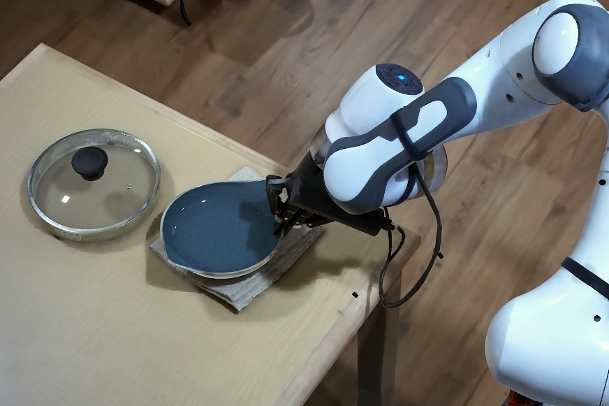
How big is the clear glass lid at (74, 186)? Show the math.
Real size ≈ 20.5 cm
Edge pixels: (27, 186), (160, 186)
Apparent size = 160 − 27 = 133 px
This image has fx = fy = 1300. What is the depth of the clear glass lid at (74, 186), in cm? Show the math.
Depth = focal length × real size ÷ apparent size = 1300 × 20.5 ÷ 133 = 200.4 cm
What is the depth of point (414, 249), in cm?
200.9
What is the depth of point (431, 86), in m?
3.224
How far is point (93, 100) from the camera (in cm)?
216.9
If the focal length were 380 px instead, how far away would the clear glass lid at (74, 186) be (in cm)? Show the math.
Depth = focal length × real size ÷ apparent size = 380 × 20.5 ÷ 133 = 58.6 cm
